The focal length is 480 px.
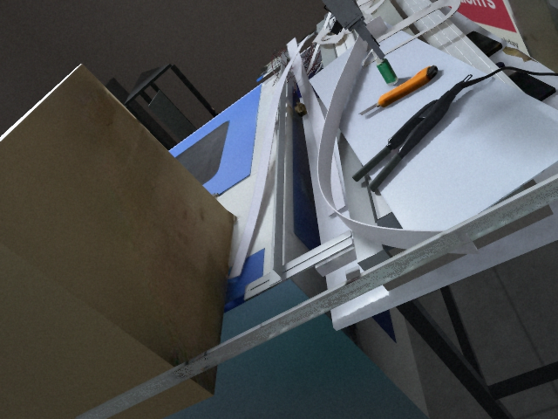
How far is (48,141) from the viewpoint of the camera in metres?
0.87

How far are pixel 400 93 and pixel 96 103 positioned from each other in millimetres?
697

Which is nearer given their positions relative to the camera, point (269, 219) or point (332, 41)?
point (269, 219)

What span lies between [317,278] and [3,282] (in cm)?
68.6

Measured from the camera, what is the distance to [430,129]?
3.099ft

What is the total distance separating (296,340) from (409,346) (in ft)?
1.78

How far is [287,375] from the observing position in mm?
1247

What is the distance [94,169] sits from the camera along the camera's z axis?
3.100 feet

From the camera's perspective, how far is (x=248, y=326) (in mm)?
1137

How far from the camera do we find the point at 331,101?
1.23 metres

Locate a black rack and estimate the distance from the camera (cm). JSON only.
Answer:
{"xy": [150, 106], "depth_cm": 308.0}

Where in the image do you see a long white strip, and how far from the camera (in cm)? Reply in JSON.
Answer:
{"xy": [268, 132], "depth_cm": 151.4}

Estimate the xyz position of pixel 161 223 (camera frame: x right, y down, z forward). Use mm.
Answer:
(-258, 30, 1045)

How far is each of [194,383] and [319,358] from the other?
0.42 metres

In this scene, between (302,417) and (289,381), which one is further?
(302,417)

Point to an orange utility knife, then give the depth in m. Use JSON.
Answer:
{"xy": [386, 98], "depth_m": 1.122}

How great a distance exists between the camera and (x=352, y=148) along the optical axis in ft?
3.60

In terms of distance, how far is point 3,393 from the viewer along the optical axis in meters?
0.90

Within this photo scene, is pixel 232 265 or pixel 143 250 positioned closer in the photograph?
pixel 143 250

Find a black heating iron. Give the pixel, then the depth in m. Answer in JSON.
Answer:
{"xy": [431, 116], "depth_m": 0.936}

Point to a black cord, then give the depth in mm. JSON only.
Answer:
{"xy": [472, 81], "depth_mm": 943}

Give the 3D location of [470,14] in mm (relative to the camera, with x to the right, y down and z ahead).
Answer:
(1048, -1068, 2605)
